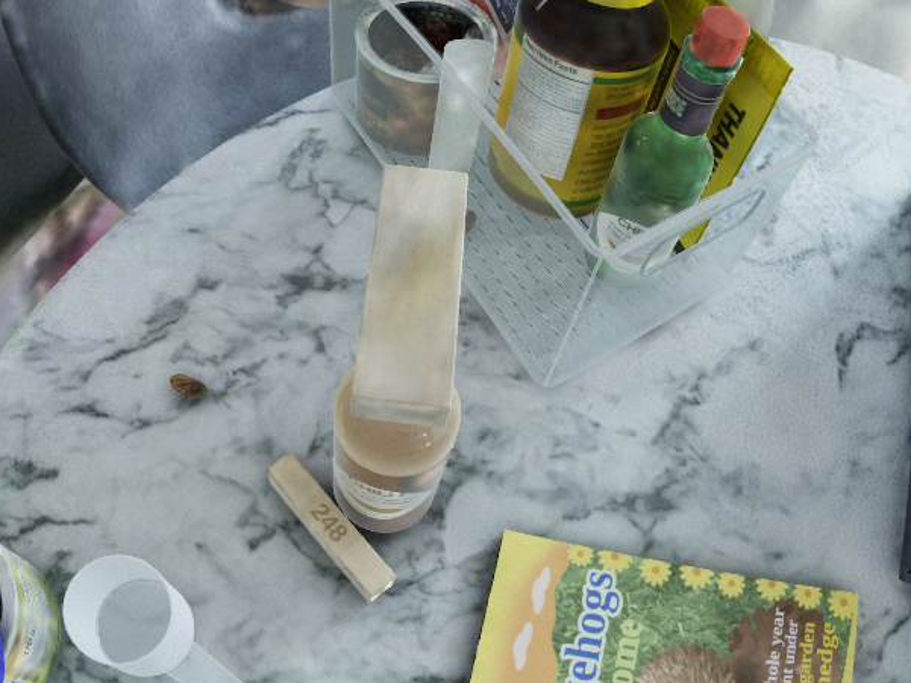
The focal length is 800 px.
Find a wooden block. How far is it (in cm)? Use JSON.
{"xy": [408, 205], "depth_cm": 22.9}
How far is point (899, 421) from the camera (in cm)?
39.8
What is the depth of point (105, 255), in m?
0.447
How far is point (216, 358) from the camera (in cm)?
41.3
